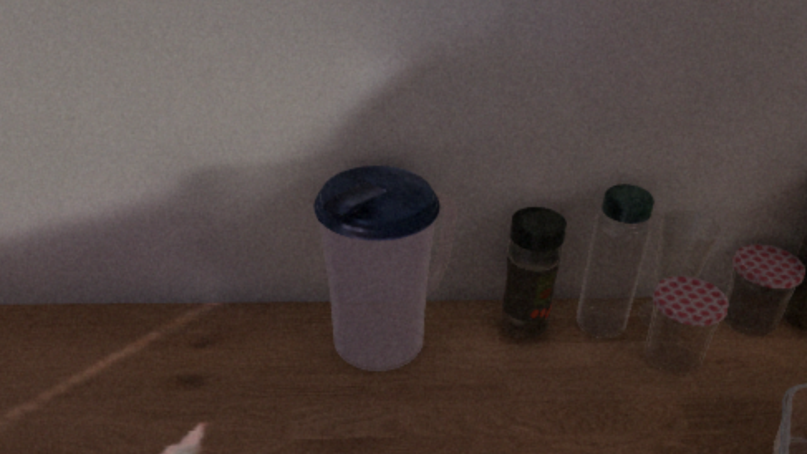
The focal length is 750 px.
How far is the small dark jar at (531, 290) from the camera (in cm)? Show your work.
Physical size ≈ 5.9 cm
Edge pixels: (505, 287), (553, 293)
Apparent size = √((553 - 505)² + (293 - 287)²) = 48 px
Depth = focal length · physical size / apparent size = 750 · 5.9 / 48 = 92.2 cm
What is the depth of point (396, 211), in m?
0.78
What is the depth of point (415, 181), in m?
0.83
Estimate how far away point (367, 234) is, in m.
0.77
